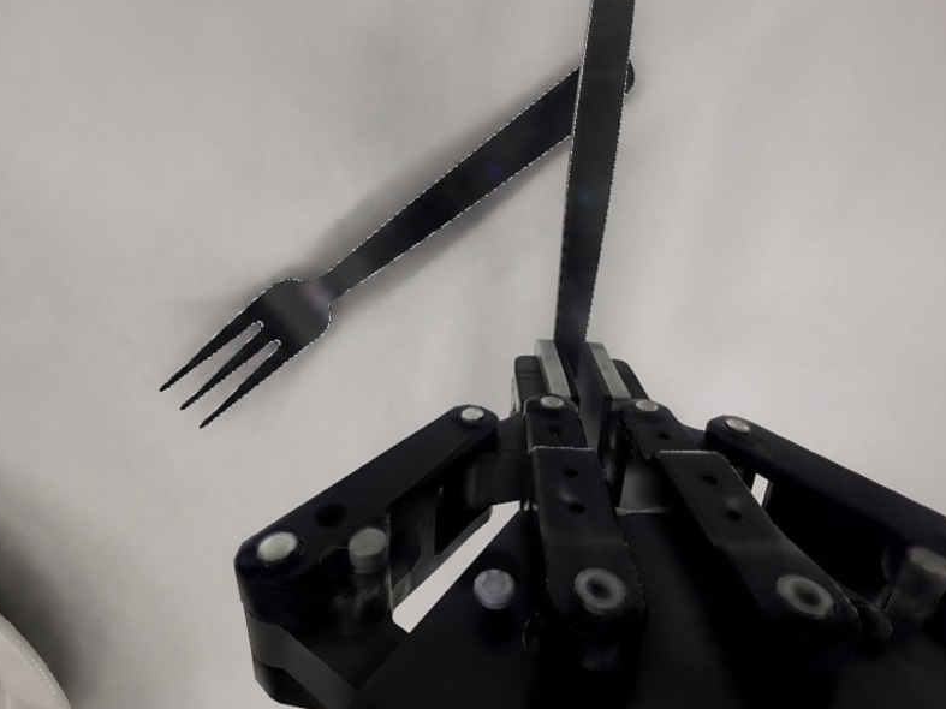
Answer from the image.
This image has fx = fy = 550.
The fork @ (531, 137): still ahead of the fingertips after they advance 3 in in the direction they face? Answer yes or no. no
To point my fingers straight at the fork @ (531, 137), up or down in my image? Go up to aim at the fork @ (531, 137).
